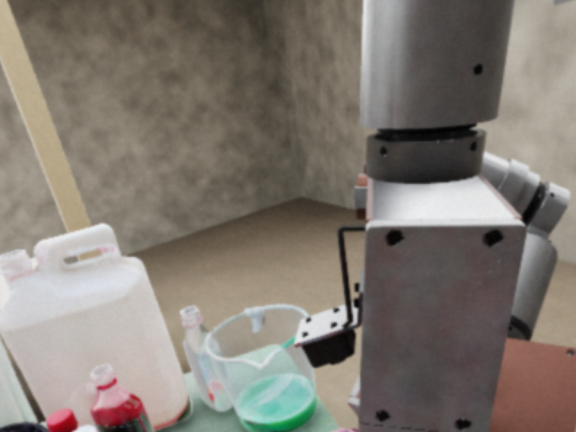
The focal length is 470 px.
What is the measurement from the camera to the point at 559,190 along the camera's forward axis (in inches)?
16.97

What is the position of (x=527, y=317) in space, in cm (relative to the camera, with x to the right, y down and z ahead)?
(17.3, 8.2, 36.5)

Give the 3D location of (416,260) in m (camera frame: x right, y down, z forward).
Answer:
(0.037, 0.016, 0.149)

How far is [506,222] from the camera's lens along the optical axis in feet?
0.474

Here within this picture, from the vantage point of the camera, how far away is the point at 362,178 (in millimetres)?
771

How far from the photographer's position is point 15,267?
0.556 m

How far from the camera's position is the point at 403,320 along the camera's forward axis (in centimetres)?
15.5

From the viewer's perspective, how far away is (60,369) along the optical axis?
550mm

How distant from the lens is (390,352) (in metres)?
0.158

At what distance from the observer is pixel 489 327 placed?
15.1 centimetres

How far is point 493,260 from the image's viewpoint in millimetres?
146

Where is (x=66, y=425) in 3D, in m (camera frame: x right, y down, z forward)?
(-0.249, 0.236, 0.459)
